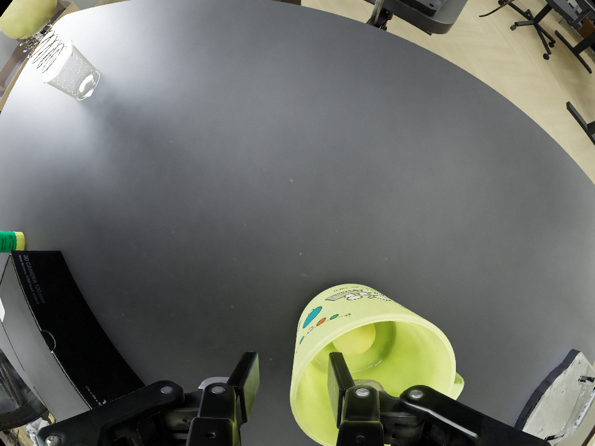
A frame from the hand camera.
From where this photo was taken, how far away is the surface at (494,255) (metres)? Reply in plain English. The surface at (494,255) sits 0.193 m from the camera.
What's the camera's distance to the surface at (47,257) (metres)? Reply in plain English. The range from the camera to the surface at (47,257) is 0.179 m.
Which sits closer to the camera, the clear cup at (77,80) or the black box at (60,313), in this frame? Reply in plain English. Of the black box at (60,313) and the clear cup at (77,80), the one nearer the lens is the black box.
I'm trying to figure out if the surface at (323,7) or the silver metal plate at (537,392) is closer to the camera. Which? Reply in plain English. Of the two, the surface at (323,7) and the silver metal plate at (537,392), the one nearest the camera is the silver metal plate at (537,392).
How much is the distance from the black box at (60,313) to the clear cup at (77,80) (metres)? Reply in plain English. The real-world distance between the black box at (60,313) and the clear cup at (77,80) is approximately 0.263 m.
Distance from camera to the surface at (320,210): does it exceed 0.088 m? yes
Could you check if the surface at (210,236) is closer to the camera than 0.1 m? no
